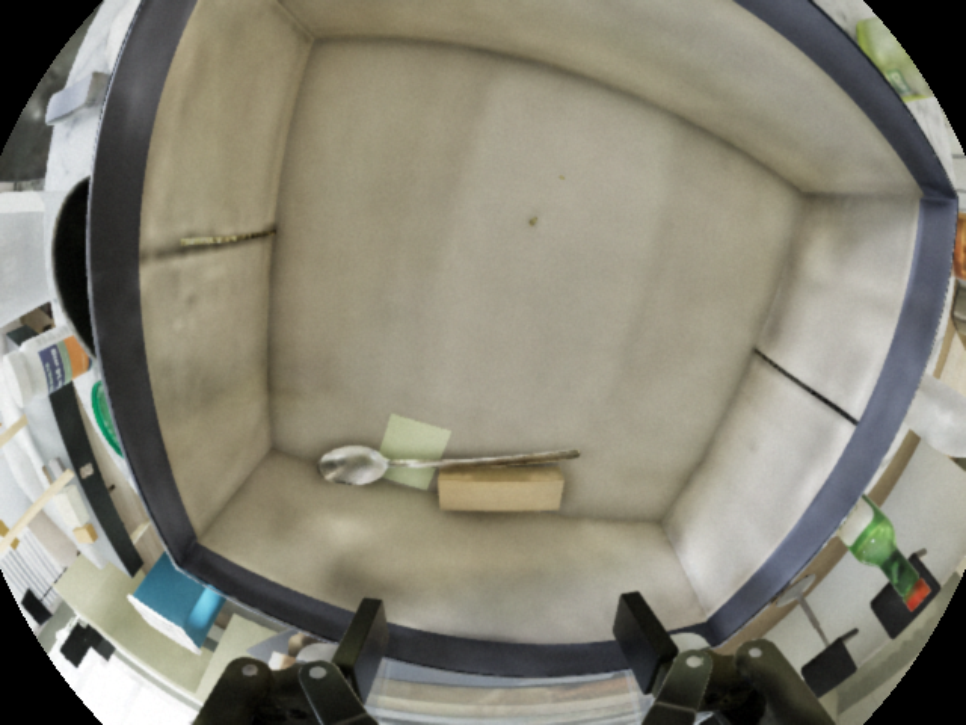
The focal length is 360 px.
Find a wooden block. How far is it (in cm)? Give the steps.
Pixel: (513, 494)
Edge pixels: (439, 488), (562, 488)
Span in pixels = 562 - 439 = 123 px
Physical span: about 7.5 cm
Depth = focal length * physical span / span in pixels = 360 * 7.5 / 123 = 22.0 cm
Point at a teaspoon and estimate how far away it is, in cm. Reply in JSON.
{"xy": [353, 473], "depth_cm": 21.7}
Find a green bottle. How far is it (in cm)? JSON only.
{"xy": [853, 529], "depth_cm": 17.6}
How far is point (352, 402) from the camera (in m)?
0.204
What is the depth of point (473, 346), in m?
0.191
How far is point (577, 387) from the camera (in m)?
0.198
